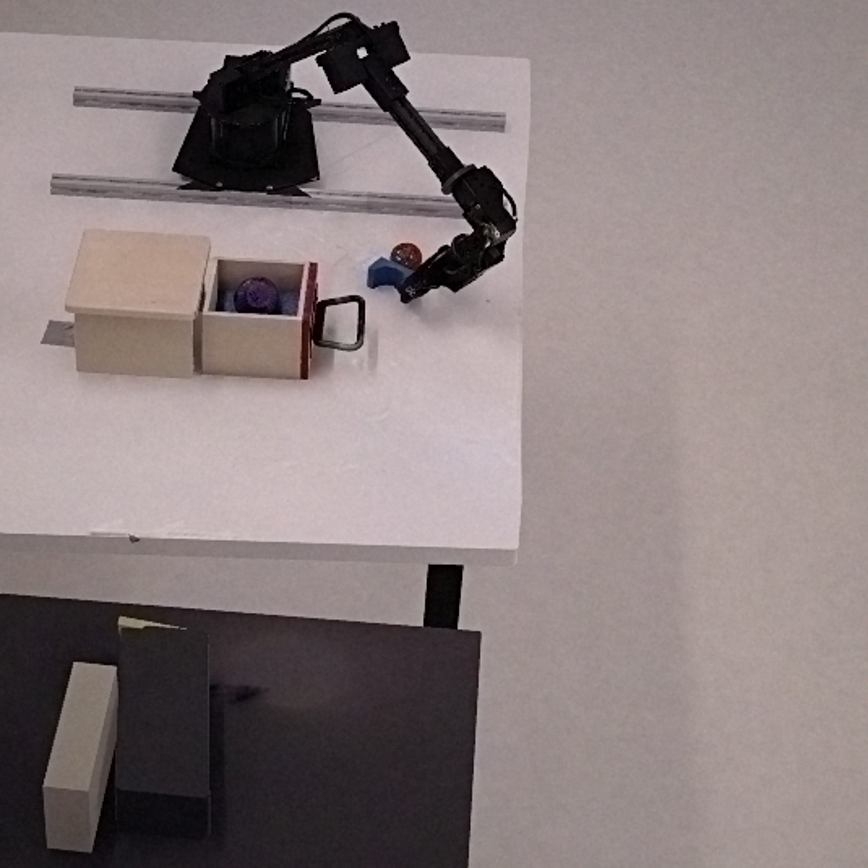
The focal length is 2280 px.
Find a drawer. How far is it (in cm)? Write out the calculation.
Position in the image: (226, 346)
Endpoints: (202, 315), (364, 324)
Apparent span = sqrt((364 - 202)^2 + (324 - 315)^2) = 162 px
Real span ≈ 19.4 cm
Depth = focal length * real span / apparent span = 2280 * 19.4 / 162 = 273.0 cm
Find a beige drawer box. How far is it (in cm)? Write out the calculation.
Position in the image: (137, 271)
Endpoints: (131, 374), (140, 232)
Apparent span = sqrt((140 - 131)^2 + (374 - 232)^2) = 142 px
Real span ≈ 17.1 cm
Depth = focal length * real span / apparent span = 2280 * 17.1 / 142 = 274.6 cm
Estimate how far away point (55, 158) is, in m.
2.960
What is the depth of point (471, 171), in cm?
265.7
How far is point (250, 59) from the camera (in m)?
2.861
